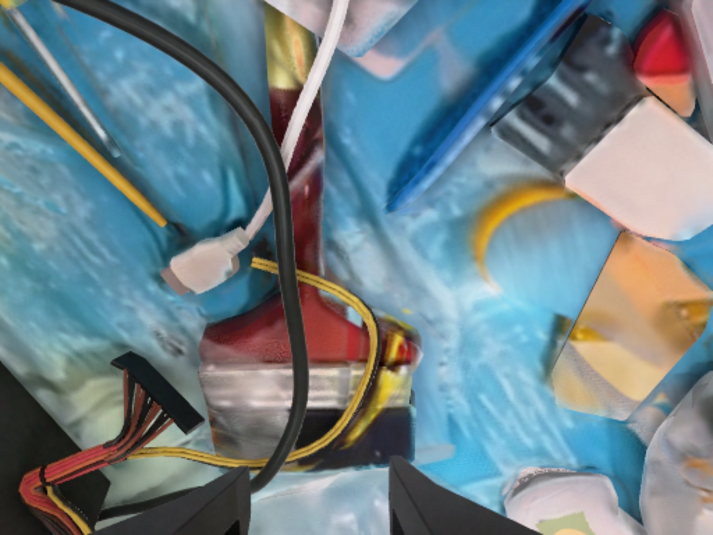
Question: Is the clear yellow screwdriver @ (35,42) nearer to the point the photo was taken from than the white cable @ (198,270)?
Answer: yes

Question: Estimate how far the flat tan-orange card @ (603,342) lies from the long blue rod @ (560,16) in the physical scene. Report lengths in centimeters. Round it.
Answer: About 16 centimeters apart.

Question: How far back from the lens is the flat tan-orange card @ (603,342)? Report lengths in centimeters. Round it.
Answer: It's roughly 29 centimeters from the lens.

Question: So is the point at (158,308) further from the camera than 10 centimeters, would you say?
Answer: yes

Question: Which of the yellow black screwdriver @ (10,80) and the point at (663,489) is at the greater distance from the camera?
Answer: My answer is the point at (663,489).

